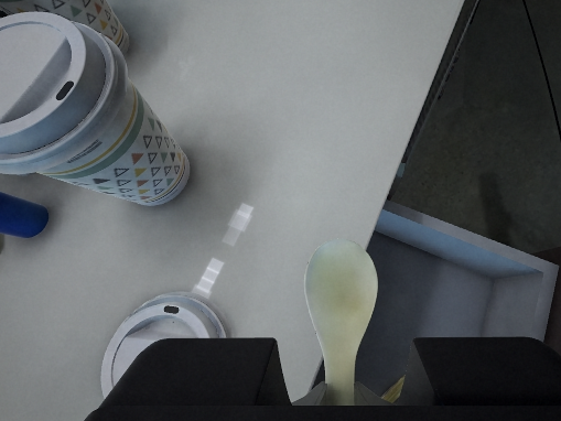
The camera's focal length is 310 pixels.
Prompt: Along the approach axis only, how far from the fingertips to the white lid at pixel (x=60, y=66)? I need it in meters. Round it.
Response: about 0.06 metres

Prompt: After a 0.05 metres push forward along its pointing axis, is the end effector still shy of the blue cylinder at pixel (x=24, y=220)? (Y/N)
Response: Y

Prompt: To center the gripper's aim on the white lid at pixel (x=60, y=66), which vertical direction in the camera picture?
Response: up

Prompt: What planar move lines the claw up with the blue cylinder at pixel (x=24, y=220), no forward motion? I need it in meters. Round it.
Response: left by 0.24 metres, then up by 0.03 metres

